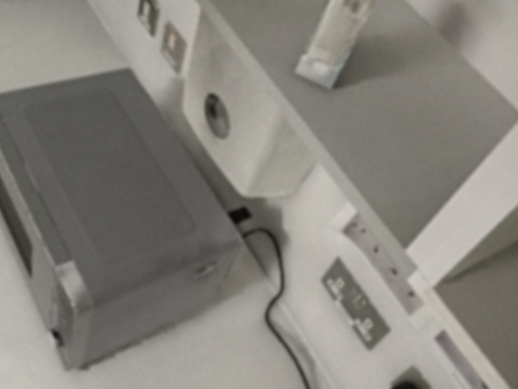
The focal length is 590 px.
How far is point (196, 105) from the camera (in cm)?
102.1
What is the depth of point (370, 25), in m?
0.69
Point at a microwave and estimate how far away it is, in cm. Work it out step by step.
Position in the image: (91, 157)
Endpoints: (64, 80), (170, 322)
Size in the image = sqrt((170 - 64)**2 + (322 - 80)**2) = 264 px
Actual size ~ 47.5 cm
Depth = focal length * actual size / size in the image = 590 * 47.5 / 264 = 106.2 cm
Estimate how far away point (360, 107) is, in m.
0.59
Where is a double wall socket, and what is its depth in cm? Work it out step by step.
Position in the image: (363, 328)
Endpoints: (329, 267), (380, 342)
Size in the image = sqrt((380 - 329)**2 + (342 - 267)**2) = 91 px
Actual size ~ 14.7 cm
Depth = focal length * actual size / size in the image = 590 * 14.7 / 91 = 95.3 cm
